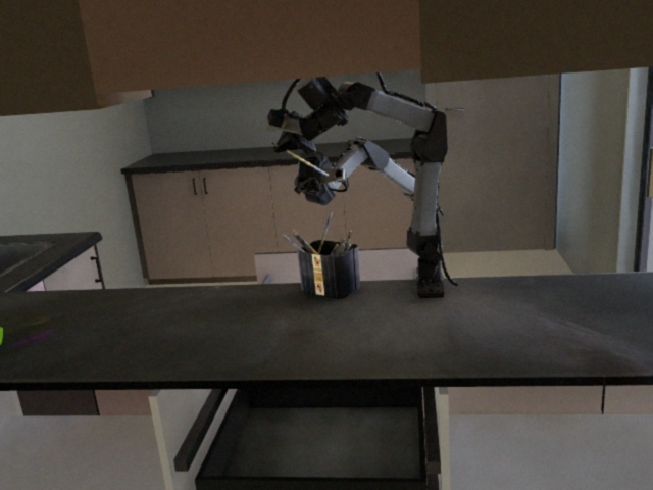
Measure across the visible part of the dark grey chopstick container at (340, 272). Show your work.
True size ≈ 16.3 cm
Edges: (300, 271), (358, 268)
Apparent size = √((358 - 300)² + (271 - 268)²) = 58 px
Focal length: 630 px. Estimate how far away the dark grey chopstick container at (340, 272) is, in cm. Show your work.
Distance from the camera = focal length · true size / apparent size = 630 · 16.3 / 58 = 177.1 cm
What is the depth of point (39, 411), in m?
2.06
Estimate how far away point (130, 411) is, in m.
2.02
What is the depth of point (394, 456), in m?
1.67
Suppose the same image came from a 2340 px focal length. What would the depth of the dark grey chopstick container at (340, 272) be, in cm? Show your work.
Distance from the camera = focal length · true size / apparent size = 2340 · 16.3 / 58 = 657.6 cm
